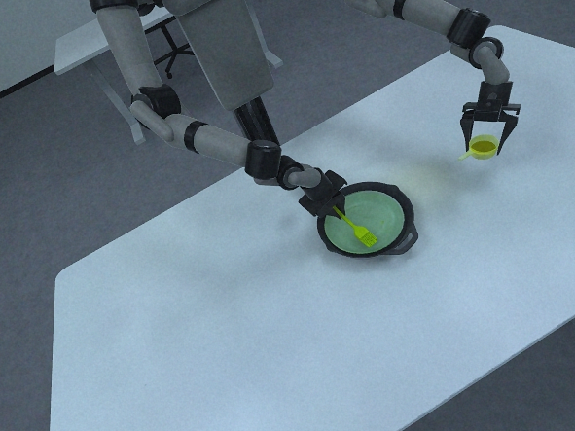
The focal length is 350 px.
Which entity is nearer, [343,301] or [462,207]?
[343,301]

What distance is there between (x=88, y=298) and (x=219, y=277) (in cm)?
39.0

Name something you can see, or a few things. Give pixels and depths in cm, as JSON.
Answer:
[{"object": "black cast iron frying pan", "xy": [401, 199], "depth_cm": 81.0}, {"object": "green silicone basting brush", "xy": [368, 236], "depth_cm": 76.6}]

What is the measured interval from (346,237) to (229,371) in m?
0.380

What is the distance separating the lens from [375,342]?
650mm

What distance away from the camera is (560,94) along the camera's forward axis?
88.9 centimetres

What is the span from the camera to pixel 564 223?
68.2 centimetres

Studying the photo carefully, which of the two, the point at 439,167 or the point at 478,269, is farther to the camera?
the point at 439,167

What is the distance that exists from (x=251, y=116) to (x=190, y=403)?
0.871 meters

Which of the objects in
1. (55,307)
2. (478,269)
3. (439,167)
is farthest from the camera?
(55,307)

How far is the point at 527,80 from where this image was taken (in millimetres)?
957

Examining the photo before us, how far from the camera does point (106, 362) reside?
2.629 feet

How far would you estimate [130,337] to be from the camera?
825mm

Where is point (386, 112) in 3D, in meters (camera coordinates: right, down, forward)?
(0.298, -0.310, 1.052)

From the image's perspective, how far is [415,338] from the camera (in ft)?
2.080

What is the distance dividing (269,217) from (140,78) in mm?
435

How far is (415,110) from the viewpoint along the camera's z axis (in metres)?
1.018

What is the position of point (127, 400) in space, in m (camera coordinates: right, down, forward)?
(-0.333, 0.386, 0.728)
